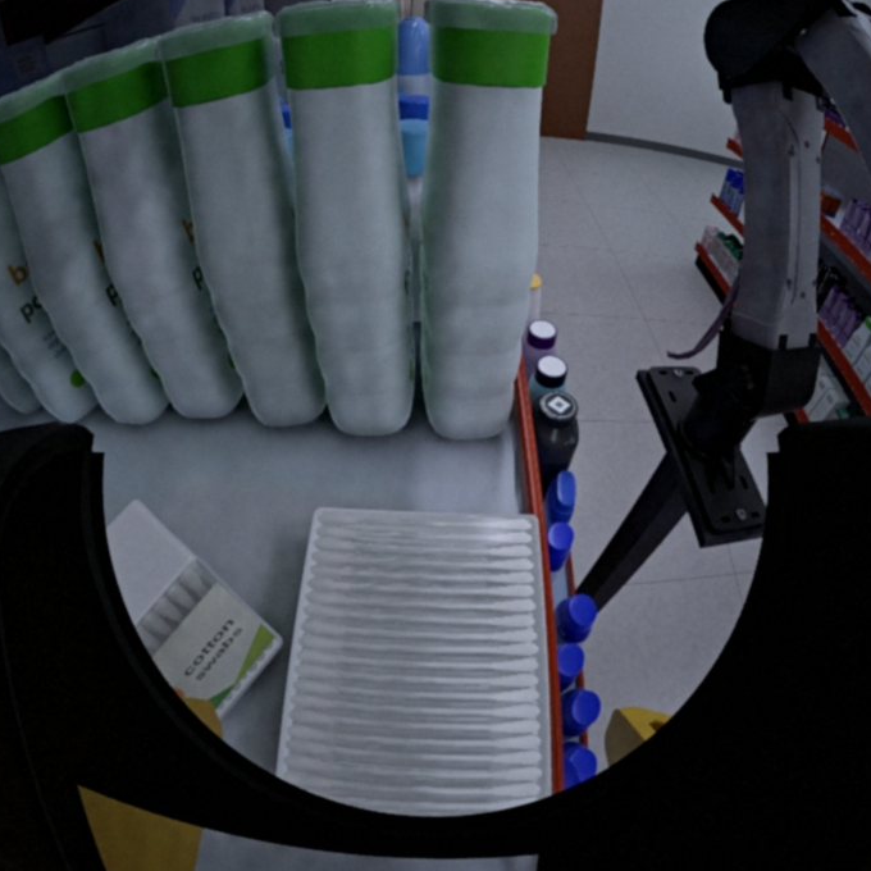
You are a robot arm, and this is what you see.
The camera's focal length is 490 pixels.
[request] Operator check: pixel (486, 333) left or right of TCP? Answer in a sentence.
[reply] The lateral correction needed for pixel (486, 333) is to the right.
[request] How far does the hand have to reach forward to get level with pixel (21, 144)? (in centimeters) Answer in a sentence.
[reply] Counting only the direction the gripper points, pixel (21, 144) is ahead of the jaw tips by 7.2 centimeters.
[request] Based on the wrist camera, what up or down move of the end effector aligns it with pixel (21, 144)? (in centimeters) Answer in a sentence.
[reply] In the gripper's frame, pixel (21, 144)'s up/down displacement from the approach line is 15.9 centimeters up.
